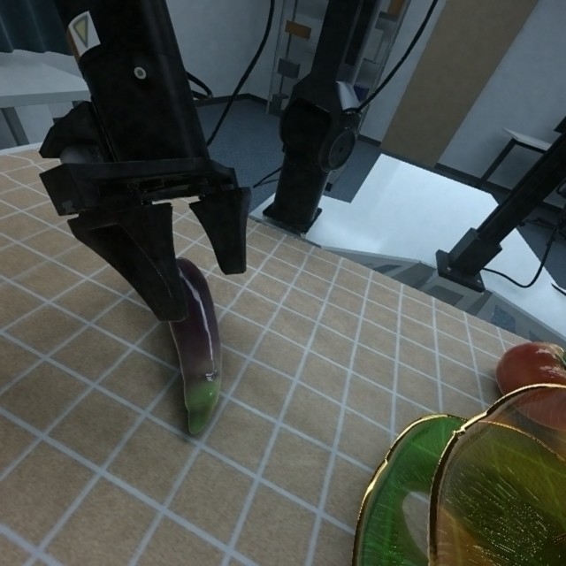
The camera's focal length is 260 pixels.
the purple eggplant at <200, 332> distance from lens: 212 mm
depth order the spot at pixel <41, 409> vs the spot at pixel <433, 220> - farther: the spot at pixel <433, 220>
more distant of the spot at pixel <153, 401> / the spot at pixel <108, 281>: the spot at pixel <108, 281>
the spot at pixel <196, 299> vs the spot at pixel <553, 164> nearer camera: the spot at pixel <196, 299>
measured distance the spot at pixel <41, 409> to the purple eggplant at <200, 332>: 117 mm
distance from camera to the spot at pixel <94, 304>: 247 mm
